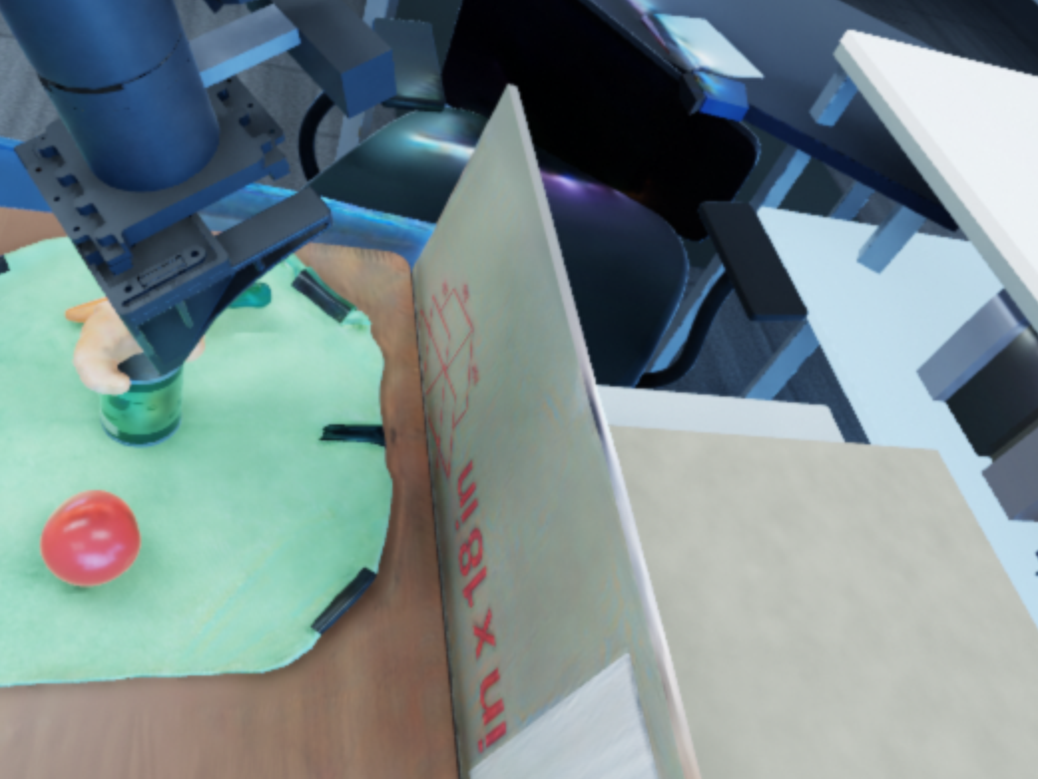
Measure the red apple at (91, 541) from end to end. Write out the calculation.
Physical span: about 4.4 cm
Edge pixels: (57, 507), (123, 572)
Span in the image = sqrt((123 - 57)^2 + (572 - 507)^2) = 93 px
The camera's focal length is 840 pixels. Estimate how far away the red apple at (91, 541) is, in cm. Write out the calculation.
Distance from the camera = focal length * physical span / span in the image = 840 * 4.4 / 93 = 39.7 cm
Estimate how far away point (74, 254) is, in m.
0.555
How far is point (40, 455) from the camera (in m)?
0.457
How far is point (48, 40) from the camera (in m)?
0.286
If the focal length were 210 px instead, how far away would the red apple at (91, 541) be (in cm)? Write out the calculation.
Distance from the camera = focal length * physical span / span in the image = 210 * 4.4 / 93 = 9.9 cm
